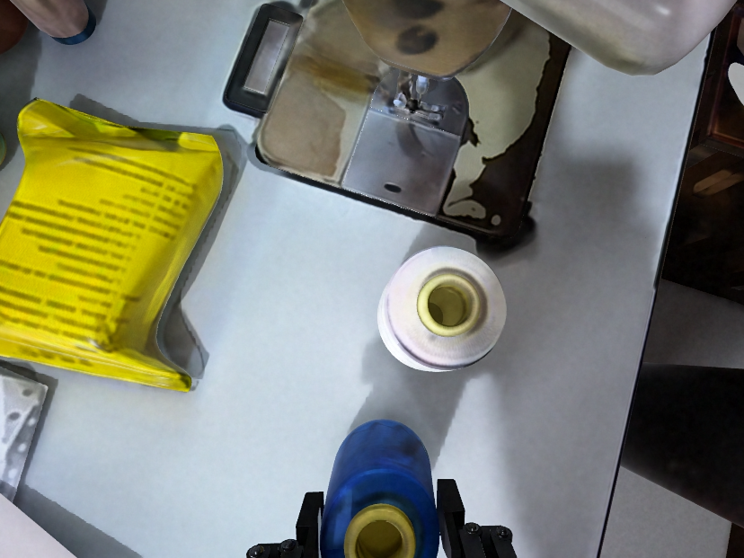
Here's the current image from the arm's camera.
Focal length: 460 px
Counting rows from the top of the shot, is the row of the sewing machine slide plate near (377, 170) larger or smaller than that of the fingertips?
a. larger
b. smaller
b
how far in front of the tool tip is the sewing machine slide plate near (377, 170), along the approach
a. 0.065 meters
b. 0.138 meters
b
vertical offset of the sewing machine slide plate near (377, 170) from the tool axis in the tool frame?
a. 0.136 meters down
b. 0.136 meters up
b
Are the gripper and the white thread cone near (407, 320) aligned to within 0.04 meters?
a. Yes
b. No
b
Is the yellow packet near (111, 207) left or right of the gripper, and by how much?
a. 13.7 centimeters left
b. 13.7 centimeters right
a
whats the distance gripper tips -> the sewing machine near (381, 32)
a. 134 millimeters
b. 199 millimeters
b
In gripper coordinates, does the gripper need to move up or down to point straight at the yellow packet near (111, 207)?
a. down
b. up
b
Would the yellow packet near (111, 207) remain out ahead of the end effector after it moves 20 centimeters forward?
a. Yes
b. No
b
